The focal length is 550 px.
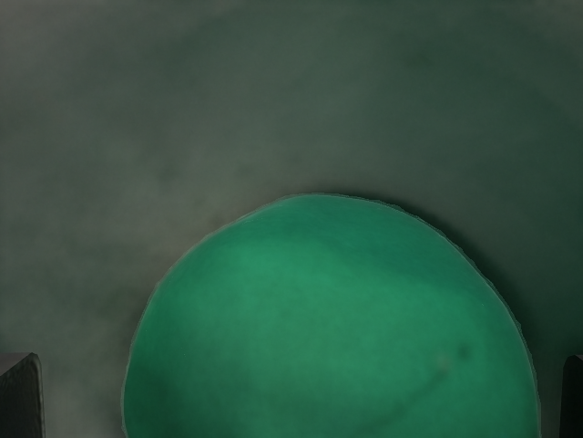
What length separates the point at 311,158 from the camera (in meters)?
0.118

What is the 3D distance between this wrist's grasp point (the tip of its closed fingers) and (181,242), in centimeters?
4.7

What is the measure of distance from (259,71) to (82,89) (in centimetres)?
3.2

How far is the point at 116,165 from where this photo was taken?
11.2 cm

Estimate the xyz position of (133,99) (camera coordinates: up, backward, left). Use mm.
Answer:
(22, -104, 30)

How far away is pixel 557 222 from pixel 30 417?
9.2 centimetres

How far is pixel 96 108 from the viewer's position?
102mm

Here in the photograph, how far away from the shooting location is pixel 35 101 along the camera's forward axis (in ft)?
0.314

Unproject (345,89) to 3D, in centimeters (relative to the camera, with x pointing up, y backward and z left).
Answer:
(2.5, -10.6, -1.0)

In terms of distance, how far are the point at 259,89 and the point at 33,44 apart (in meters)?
0.040

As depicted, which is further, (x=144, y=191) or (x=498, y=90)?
(x=144, y=191)

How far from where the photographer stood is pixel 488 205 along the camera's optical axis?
0.107 meters

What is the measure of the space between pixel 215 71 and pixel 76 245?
0.151 feet

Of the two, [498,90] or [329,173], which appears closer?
[498,90]

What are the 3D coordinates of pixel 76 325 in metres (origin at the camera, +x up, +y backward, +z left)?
(-0.023, -0.118, 0.046)

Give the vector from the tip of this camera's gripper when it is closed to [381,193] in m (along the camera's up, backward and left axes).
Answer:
(0.035, -0.024, -0.017)

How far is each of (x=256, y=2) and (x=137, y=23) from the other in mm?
20

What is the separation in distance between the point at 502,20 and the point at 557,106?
1.7 cm

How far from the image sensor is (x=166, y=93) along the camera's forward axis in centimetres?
10.6

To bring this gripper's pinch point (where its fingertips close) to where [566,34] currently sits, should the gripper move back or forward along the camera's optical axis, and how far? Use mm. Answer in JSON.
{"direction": "back", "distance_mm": 17}

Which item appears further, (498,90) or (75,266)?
(75,266)

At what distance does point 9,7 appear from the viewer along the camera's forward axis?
8.1 cm

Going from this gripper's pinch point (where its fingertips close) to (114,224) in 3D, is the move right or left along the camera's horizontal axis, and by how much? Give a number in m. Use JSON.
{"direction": "left", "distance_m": 0.040}

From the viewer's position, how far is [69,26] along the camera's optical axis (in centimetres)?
8.8

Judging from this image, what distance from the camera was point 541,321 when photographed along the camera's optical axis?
10.6 cm
